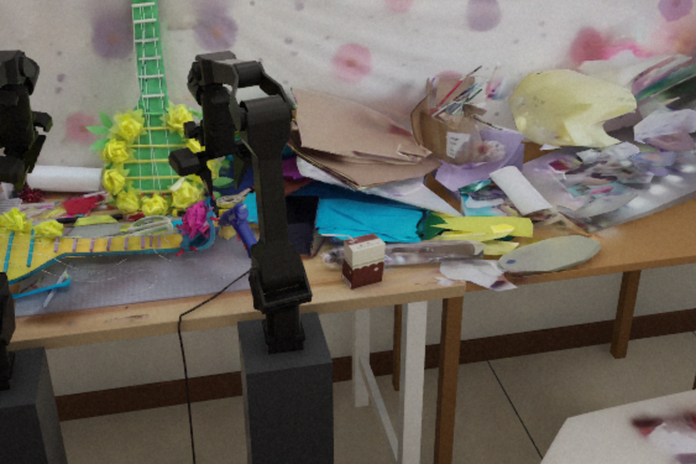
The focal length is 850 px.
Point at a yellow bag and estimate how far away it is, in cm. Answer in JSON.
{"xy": [575, 107], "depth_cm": 196.6}
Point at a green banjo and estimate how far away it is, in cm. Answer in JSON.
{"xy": [140, 139], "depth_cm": 181.1}
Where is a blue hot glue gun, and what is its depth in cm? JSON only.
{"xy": [242, 229], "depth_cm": 165.1}
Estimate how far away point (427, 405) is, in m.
2.349
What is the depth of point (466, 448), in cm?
220.4
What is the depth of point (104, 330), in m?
1.453
